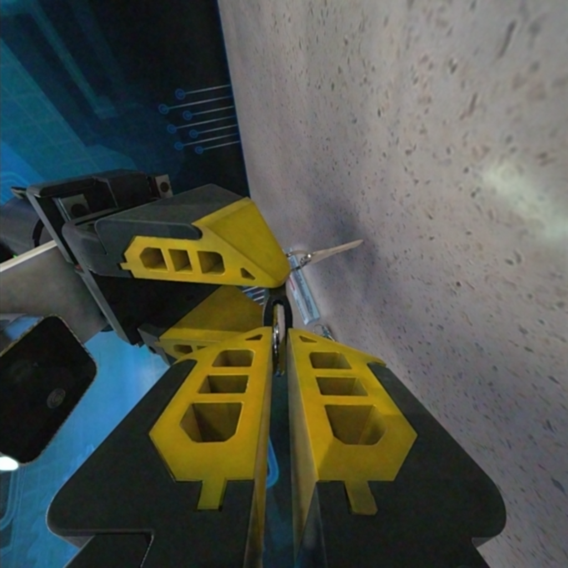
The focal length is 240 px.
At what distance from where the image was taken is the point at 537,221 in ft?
0.22

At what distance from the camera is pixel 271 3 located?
175 millimetres

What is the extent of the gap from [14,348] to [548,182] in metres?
0.17

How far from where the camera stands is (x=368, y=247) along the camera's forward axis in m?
0.15

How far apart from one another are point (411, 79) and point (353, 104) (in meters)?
0.04

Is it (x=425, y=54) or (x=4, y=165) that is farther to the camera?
(x=4, y=165)

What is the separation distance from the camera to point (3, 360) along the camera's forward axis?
0.08 metres

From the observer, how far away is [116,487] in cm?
3.1

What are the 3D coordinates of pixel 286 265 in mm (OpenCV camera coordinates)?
(1, -8, 102)

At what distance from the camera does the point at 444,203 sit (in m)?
0.09

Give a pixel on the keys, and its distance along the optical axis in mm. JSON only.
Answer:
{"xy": [315, 257], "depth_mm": 139}

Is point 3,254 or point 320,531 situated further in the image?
point 3,254

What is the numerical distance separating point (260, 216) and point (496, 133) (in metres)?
0.08

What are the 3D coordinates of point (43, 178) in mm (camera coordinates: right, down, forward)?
(-491, -215, 484)

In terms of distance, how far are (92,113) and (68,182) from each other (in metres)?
0.49

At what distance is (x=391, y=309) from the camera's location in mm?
151

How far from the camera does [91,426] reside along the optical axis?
21.42 inches

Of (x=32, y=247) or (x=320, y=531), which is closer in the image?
(x=320, y=531)
